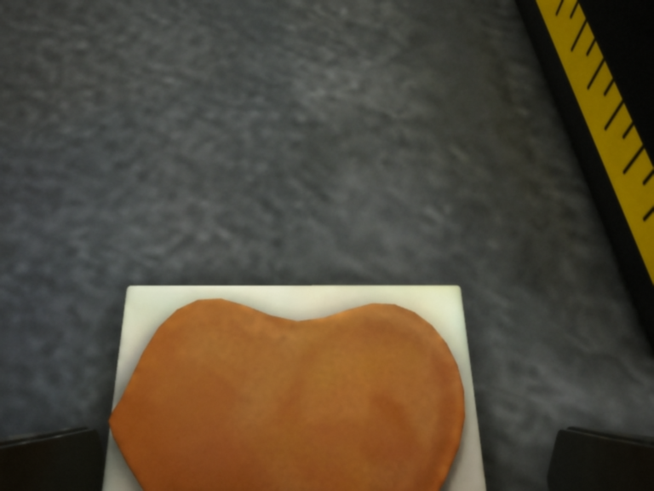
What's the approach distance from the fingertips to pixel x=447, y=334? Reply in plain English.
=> Something like 0.7 cm.
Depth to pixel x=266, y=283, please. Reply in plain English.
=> Roughly 12.6 cm.
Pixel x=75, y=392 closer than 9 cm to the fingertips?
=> yes
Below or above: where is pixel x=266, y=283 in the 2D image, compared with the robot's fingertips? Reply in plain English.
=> In the 2D image, pixel x=266, y=283 is above the robot's fingertips.
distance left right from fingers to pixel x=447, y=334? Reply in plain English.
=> From here, 1.8 cm to the right.
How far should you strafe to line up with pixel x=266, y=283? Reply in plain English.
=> 1.1 cm to the left.
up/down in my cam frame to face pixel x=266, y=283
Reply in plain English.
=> That's a move up.
